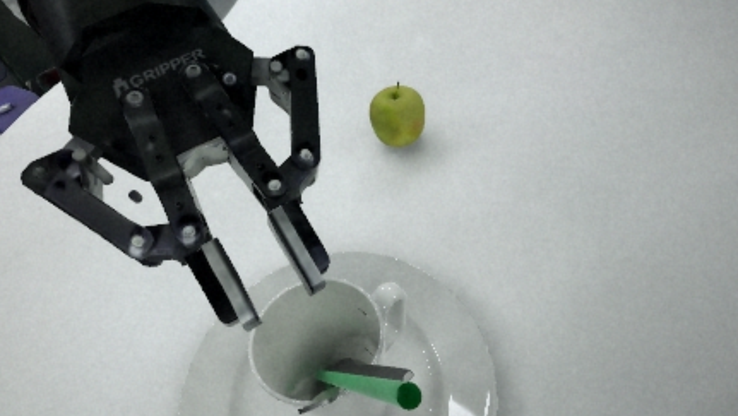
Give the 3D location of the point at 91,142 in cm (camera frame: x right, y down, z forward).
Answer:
(-11.4, -2.7, 18.4)

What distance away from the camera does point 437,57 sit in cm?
71.4

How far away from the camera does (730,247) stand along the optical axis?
42.6 centimetres

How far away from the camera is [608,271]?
1.403 feet

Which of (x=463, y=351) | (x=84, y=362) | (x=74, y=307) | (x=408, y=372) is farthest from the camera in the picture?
(x=74, y=307)

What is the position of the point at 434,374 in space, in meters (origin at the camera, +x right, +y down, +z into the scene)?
(0.052, 0.134, 0.375)

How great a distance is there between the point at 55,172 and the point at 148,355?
32.5cm

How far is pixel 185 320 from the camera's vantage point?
46.2 cm

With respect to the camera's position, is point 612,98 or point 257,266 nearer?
point 257,266

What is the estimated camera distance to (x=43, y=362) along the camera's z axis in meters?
0.454

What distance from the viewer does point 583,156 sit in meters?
0.527

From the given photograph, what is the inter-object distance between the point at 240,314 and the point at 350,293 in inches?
5.95

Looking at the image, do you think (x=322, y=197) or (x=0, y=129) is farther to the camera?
(x=0, y=129)

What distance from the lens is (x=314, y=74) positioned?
0.671 feet

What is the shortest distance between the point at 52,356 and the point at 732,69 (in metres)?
0.830

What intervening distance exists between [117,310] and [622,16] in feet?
2.543

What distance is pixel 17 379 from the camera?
445 millimetres
